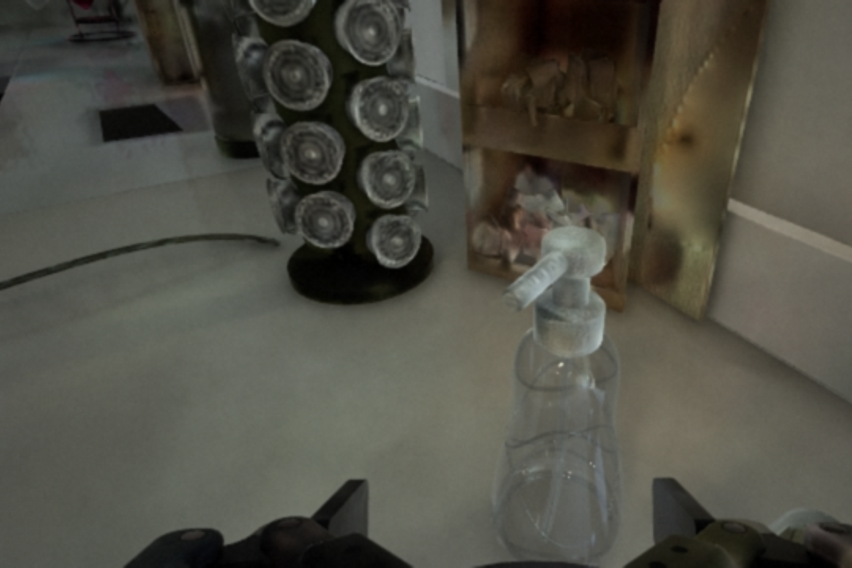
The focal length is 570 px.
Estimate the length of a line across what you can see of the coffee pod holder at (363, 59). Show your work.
True size: about 13.6 cm
Edge pixels: (260, 155), (422, 140)
Size in the image = sqrt((422 - 260)^2 + (155 - 140)^2) = 163 px
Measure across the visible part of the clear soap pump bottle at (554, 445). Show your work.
True size: about 5.8 cm
Edge pixels: (502, 443), (618, 449)
Size in the image = sqrt((618 - 502)^2 + (449 - 443)^2) = 116 px
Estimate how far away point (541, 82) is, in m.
0.463
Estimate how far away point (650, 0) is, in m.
0.383
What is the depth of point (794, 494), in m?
0.346
